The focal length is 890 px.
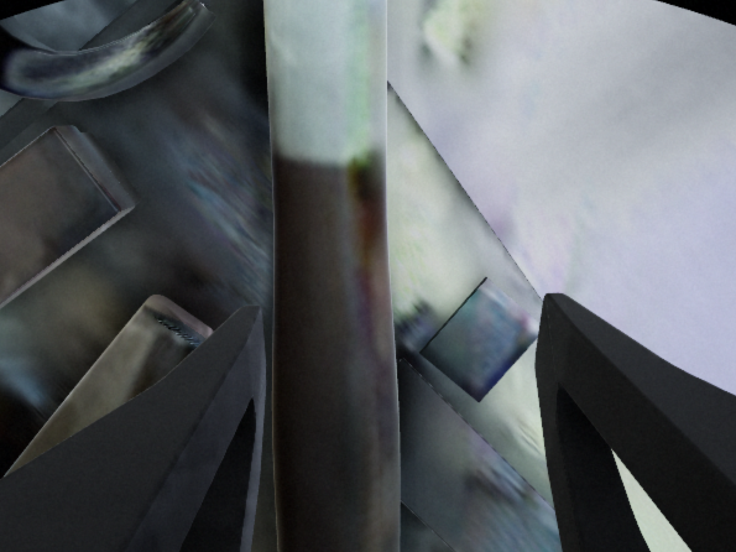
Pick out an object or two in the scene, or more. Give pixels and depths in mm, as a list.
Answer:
- steel scrap (484,336): 216 mm

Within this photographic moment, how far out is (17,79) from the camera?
16.3cm

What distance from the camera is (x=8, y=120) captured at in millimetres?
189

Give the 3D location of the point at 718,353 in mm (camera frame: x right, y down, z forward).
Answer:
(85, 19, 216)

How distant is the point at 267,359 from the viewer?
0.218 metres

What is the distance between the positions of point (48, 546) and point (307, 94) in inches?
4.71

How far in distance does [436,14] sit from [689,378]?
12.8 cm

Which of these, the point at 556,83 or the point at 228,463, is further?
the point at 556,83

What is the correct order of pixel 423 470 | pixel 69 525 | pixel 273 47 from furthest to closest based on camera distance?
pixel 423 470 > pixel 273 47 > pixel 69 525

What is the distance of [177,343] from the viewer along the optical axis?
7.69 inches

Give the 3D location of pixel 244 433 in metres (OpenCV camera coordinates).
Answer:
(-0.017, 0.022, 0.124)

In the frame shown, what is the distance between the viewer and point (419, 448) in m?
0.217

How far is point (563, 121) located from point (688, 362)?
6.7 cm

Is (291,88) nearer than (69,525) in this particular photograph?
No

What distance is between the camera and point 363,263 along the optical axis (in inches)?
7.19

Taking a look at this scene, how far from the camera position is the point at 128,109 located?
0.678ft

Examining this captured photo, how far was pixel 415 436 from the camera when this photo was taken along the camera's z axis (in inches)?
8.52

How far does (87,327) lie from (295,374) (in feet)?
0.197
